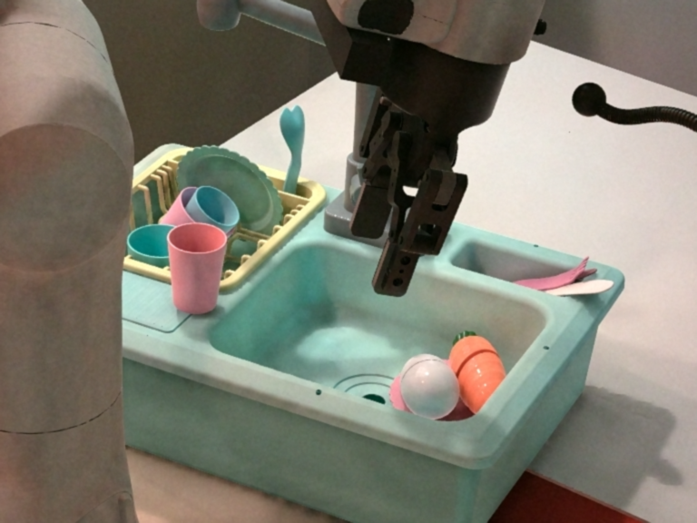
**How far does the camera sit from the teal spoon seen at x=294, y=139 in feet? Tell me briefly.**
5.5 ft.

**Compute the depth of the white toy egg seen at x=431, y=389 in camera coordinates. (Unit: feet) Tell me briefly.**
Somewhere near 5.0 ft.

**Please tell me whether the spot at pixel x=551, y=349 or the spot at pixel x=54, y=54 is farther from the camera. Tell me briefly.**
The spot at pixel x=551, y=349 is deeper.

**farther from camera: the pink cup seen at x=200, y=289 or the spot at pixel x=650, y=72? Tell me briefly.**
I'd go with the spot at pixel x=650, y=72.

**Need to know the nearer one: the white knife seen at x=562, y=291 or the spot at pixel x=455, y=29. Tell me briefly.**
The spot at pixel x=455, y=29.

